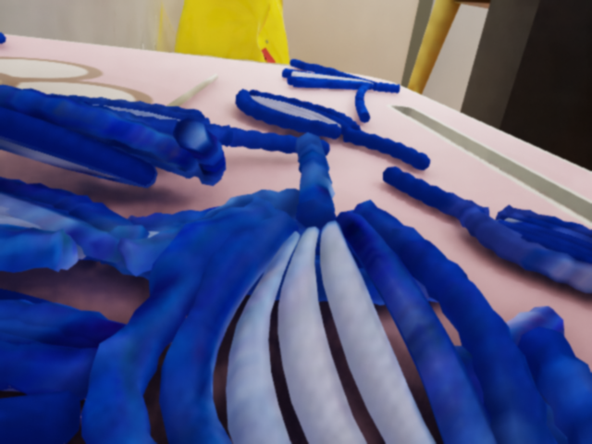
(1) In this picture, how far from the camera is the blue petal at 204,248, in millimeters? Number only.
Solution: 65
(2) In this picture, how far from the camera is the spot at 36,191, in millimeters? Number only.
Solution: 78
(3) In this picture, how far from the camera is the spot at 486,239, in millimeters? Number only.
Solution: 104
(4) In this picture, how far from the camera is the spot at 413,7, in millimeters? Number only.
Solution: 1830
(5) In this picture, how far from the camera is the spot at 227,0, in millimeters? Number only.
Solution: 932
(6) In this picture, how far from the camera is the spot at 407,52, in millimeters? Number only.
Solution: 1897
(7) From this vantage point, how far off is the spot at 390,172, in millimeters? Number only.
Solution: 140
